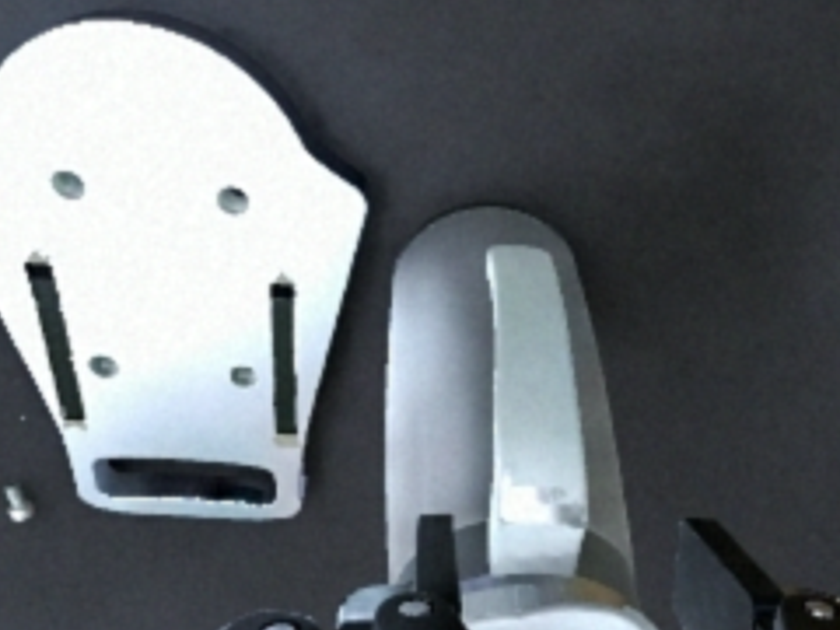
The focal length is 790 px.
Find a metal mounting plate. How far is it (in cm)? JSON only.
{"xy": [113, 281], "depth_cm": 37.6}
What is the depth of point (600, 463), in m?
0.26
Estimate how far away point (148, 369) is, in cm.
40.8
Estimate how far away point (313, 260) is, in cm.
37.3
